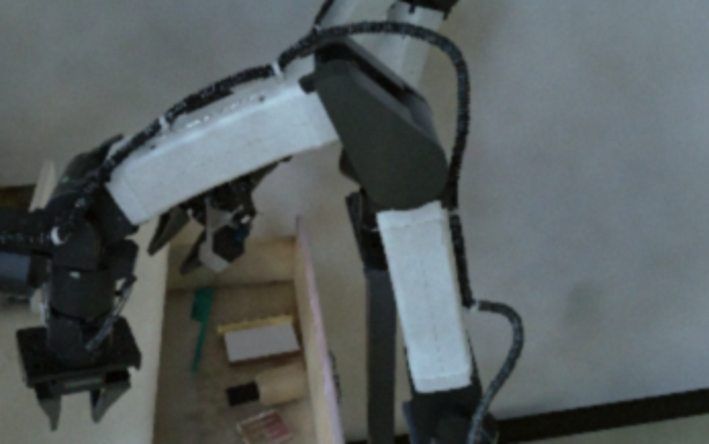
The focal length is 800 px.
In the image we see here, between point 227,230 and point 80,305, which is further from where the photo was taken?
point 227,230

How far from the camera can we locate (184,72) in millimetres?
1209

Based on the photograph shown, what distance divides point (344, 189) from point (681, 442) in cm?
101.9

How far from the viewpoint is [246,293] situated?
1298 millimetres

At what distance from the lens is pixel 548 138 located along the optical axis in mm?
1417

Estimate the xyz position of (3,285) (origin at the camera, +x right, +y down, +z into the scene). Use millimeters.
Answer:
(-289, 52, 637)

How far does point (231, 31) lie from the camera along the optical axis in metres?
1.192

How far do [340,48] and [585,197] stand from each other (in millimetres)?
995

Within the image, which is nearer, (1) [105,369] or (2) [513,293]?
(1) [105,369]

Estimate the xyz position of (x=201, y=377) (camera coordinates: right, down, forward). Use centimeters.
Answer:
(-22.0, 22.3, 113.2)

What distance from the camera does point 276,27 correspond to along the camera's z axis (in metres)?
1.204

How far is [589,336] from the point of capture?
5.569ft

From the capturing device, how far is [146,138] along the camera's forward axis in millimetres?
590

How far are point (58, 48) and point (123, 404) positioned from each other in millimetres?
550

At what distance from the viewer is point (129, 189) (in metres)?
0.593

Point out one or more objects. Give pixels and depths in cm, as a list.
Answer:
- eyeshadow palette [276, 434]: 102.8 cm
- flat rectangular box [252, 338]: 118.3 cm
- beige foundation bottle [287, 389]: 107.2 cm

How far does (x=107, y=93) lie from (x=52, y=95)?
0.082 metres

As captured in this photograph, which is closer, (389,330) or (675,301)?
(389,330)
